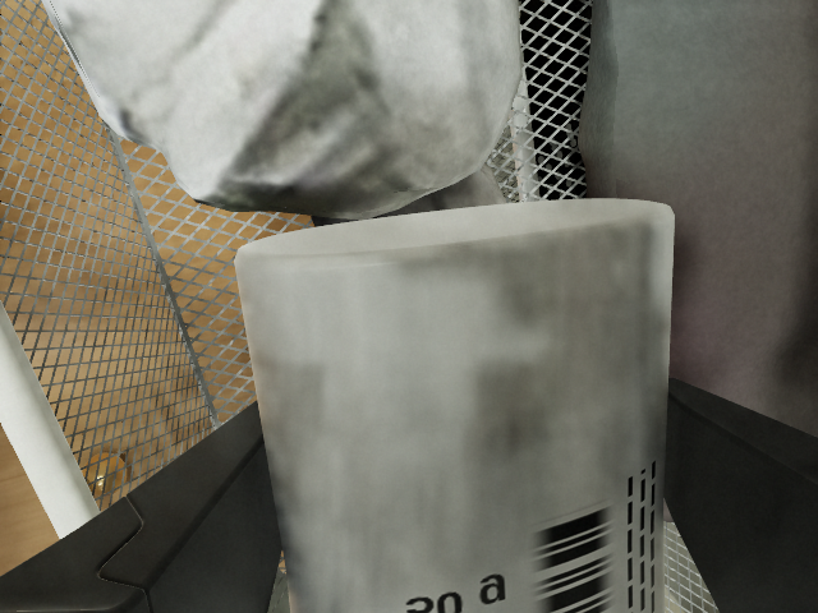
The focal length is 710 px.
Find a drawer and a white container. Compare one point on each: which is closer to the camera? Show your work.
Drawer: pixel (51, 455), depth ~ 17.9 cm
White container: pixel (527, 364), depth ~ 7.9 cm
Comparison: 7.9 < 17.9
Closer to the camera: white container
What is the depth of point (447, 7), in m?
0.193
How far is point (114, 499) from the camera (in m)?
0.875
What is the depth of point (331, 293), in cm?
7.3
